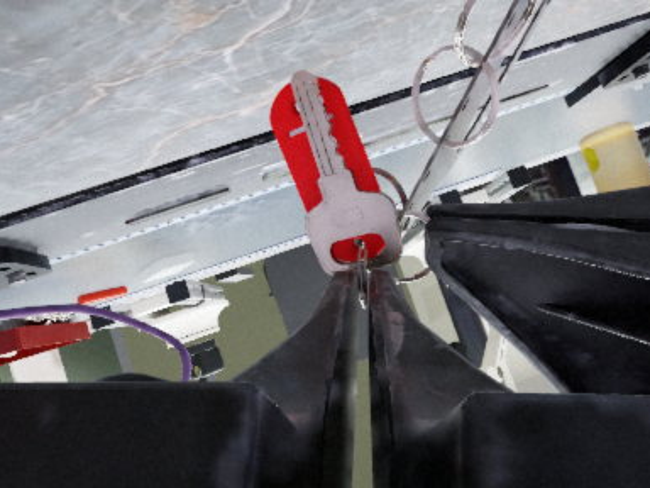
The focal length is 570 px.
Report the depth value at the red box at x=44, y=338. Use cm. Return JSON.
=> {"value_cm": 70.5}
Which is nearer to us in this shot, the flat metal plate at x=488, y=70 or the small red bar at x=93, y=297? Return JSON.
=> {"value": "flat metal plate"}
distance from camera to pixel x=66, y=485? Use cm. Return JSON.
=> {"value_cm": 2.9}
